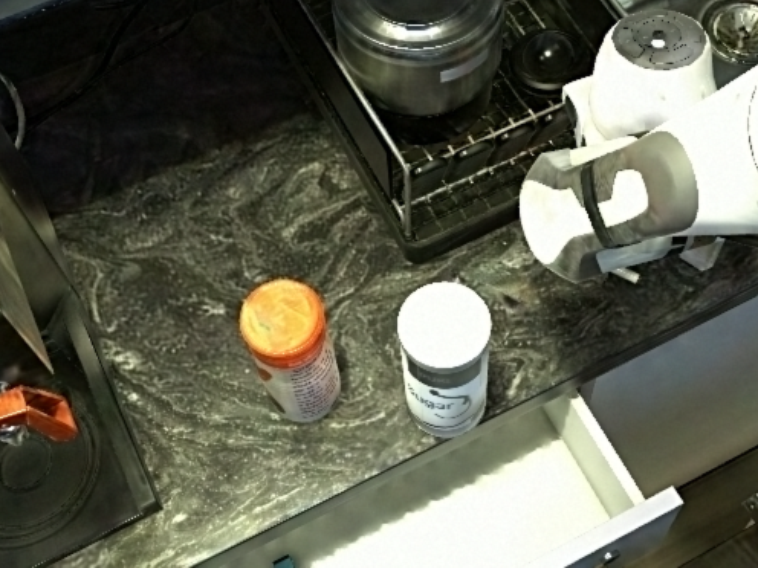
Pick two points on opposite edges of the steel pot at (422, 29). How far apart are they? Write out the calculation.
Physical span ≈ 15.8 cm
Edges: (336, 35), (502, 35)
Span in the image = 502 − 336 = 166 px
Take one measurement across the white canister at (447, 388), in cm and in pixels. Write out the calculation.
Physical span ≈ 7.3 cm
Edges: (405, 390), (485, 388)
Span in the image = √((485 − 405)² + (390 − 388)²) = 80 px
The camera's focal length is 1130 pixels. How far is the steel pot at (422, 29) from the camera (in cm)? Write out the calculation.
Depth = focal length × physical span / span in the image = 1130 × 15.8 / 166 = 107.6 cm
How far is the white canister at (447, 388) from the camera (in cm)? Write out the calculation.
Depth = focal length × physical span / span in the image = 1130 × 7.3 / 80 = 103.1 cm
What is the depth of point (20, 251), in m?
1.027
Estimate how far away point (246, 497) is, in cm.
106.3
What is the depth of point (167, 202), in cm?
123.3
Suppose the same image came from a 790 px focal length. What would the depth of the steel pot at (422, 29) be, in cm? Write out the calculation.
Depth = focal length × physical span / span in the image = 790 × 15.8 / 166 = 75.2 cm
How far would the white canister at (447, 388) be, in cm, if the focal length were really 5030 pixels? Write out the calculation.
Depth = focal length × physical span / span in the image = 5030 × 7.3 / 80 = 459.0 cm
